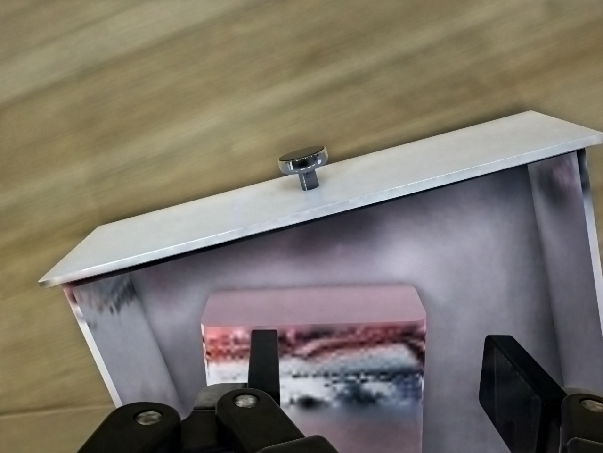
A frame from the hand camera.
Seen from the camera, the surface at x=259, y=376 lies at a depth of 13.6 cm.
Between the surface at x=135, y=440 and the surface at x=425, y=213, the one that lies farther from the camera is the surface at x=425, y=213.
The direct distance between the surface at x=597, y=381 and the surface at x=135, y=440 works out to 15.8 cm.
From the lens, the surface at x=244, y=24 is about 20.1 cm away.
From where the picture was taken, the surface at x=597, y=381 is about 19.7 cm away.
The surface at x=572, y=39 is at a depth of 20.3 cm.
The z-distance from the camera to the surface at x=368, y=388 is 20.3 cm.
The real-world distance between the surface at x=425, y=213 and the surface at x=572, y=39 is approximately 7.7 cm.
